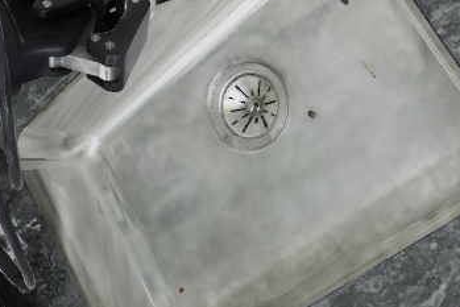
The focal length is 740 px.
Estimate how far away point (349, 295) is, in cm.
73.0
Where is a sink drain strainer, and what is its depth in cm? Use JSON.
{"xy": [260, 111], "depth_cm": 96.7}
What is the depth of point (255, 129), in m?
0.962
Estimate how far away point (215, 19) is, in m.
0.942
